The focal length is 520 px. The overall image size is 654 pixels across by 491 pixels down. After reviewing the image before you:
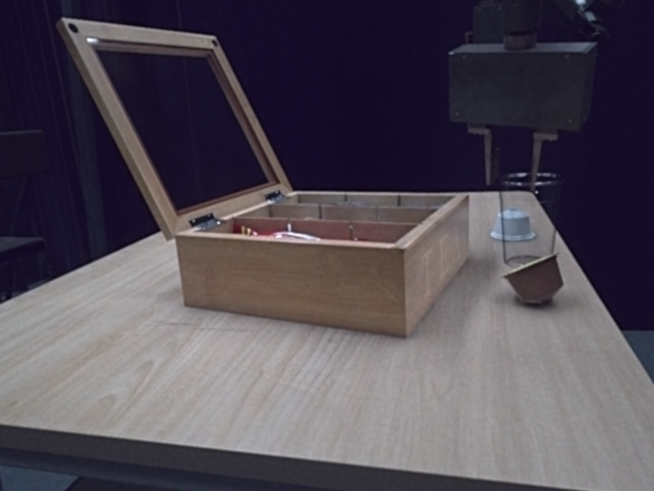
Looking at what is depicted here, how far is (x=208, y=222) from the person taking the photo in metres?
0.540

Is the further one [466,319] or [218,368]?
[466,319]

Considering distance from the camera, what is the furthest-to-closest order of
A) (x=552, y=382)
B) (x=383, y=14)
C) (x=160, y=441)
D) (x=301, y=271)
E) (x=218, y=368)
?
(x=383, y=14)
(x=301, y=271)
(x=218, y=368)
(x=552, y=382)
(x=160, y=441)

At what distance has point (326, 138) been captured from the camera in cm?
197.5

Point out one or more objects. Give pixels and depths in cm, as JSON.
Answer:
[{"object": "clear plastic cup", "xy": [540, 211], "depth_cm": 53.1}, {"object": "coffee capsule", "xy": [538, 288], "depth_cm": 44.5}, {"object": "light wooden tea box", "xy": [412, 255], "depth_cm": 41.7}]

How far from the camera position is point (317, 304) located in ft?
1.462

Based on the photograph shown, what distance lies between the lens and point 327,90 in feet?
6.317

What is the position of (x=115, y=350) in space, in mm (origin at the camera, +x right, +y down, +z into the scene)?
(-175, 86, 434)

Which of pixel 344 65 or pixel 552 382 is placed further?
pixel 344 65

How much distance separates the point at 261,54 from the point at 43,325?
5.443 feet

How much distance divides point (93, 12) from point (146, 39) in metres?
1.492

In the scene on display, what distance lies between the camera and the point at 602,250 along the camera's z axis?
1.804 meters

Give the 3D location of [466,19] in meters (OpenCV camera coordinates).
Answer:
(0.439, -0.714, 1.655)

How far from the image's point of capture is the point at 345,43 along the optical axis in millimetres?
1828

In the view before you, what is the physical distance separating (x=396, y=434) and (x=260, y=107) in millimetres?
1847

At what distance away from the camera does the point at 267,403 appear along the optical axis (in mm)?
340

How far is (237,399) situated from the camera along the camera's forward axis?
13.68 inches

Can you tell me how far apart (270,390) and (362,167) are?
163.0cm
